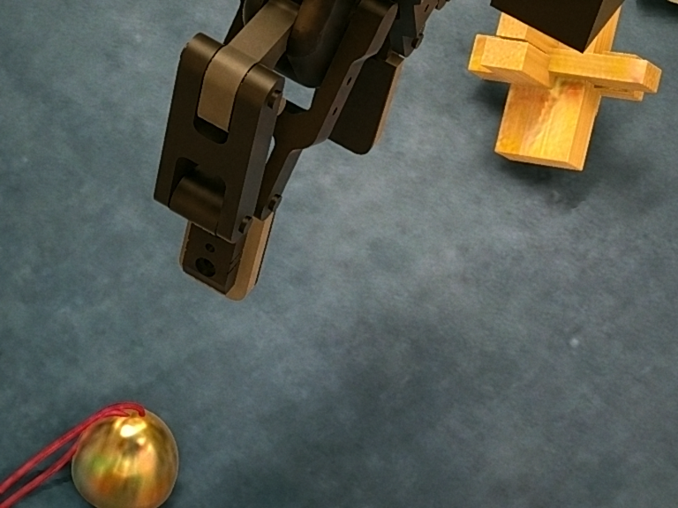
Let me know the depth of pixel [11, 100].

32.8 inches

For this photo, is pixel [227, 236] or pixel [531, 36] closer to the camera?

pixel [227, 236]

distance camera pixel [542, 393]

31.2 inches

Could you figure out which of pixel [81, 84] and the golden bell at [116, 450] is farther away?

pixel [81, 84]

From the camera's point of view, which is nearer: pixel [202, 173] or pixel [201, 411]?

pixel [202, 173]

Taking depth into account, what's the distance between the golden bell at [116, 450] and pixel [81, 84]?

7.0 inches

